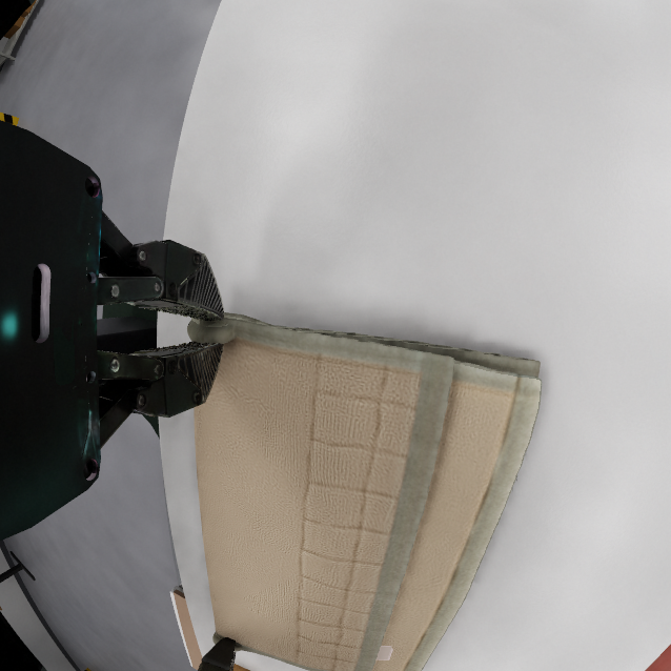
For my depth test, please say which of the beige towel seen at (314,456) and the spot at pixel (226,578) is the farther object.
the spot at pixel (226,578)
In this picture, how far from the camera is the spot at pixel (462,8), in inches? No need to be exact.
6 in
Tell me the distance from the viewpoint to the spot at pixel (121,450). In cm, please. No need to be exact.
136 cm
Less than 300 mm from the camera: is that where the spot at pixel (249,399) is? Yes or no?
yes
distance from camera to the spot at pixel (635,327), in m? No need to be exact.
0.16 m
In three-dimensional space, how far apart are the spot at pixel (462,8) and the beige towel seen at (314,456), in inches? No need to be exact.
13 in
